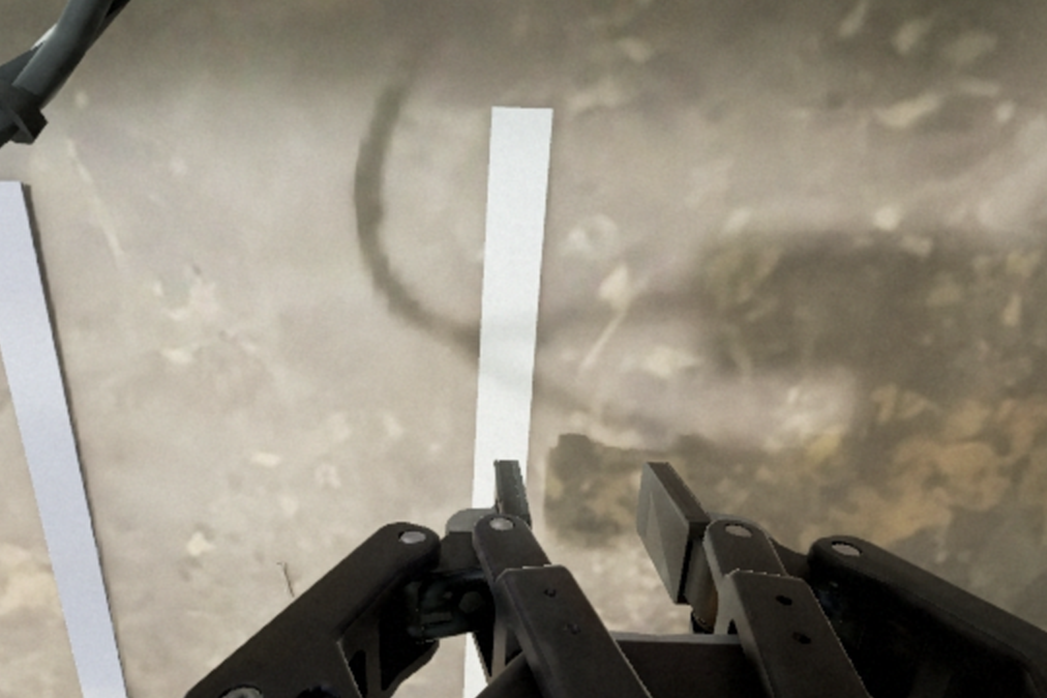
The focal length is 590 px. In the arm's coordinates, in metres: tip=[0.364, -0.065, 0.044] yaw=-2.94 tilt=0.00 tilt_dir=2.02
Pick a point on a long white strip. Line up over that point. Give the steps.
Long white strip: at (525, 140)
Spot straight below the gripper: (554, 433)
Offset right in the image ≈ -0.017 m
Offset up in the image ≈ 0.096 m
Image right, in the arm's axes = (cos(yaw), sin(yaw)) = (cos(-2.94), sin(-2.94)) = (-0.980, -0.200)
Image up, in the arm's axes = (-sin(yaw), cos(yaw)) = (0.200, -0.980)
Move = offset right × image right + offset up × image up = -0.017 × (-0.980, -0.200) + 0.096 × (0.200, -0.980) = (0.036, -0.091) m
New position = tip + move = (0.364, -0.065) + (0.036, -0.091) = (0.400, -0.156) m
Length of the move = √(0.036² + (-0.091)²) = 0.098 m
Lined up already (within 0.02 m)? 0.098 ≥ 0.02, so no
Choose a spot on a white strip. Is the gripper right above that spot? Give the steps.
White strip: at (95, 635)
Spot straight below the gripper: (554, 433)
Offset right in the image ≈ -0.187 m
Offset up in the image ≈ -0.096 m
Image right, in the arm's axes = (cos(yaw), sin(yaw)) = (cos(-2.94), sin(-2.94)) = (-0.980, -0.200)
Image up, in the arm's axes = (-sin(yaw), cos(yaw)) = (0.200, -0.980)
Move = offset right × image right + offset up × image up = -0.187 × (-0.980, -0.200) + (-0.096) × (0.200, -0.980) = (0.164, 0.131) m
New position = tip + move = (0.364, -0.065) + (0.164, 0.131) = (0.528, 0.066) m
Length of the move = √(0.164² + 0.131²) = 0.210 m
Lined up (within 0.02 m)? 0.210 ≥ 0.02, so no
